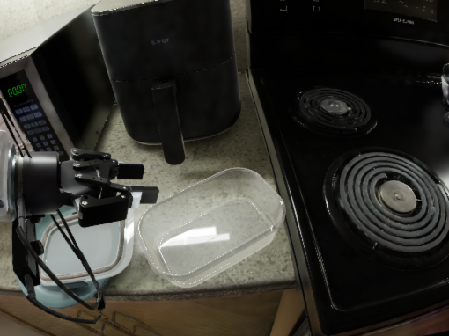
how big is the clear container lengthwise
I'd put the clear container at 20.4cm.

Would a 7cm slot accommodate the clear container widthwise? (yes/no)
no

depth from camera for the clear container
Somewhere near 46.3cm.

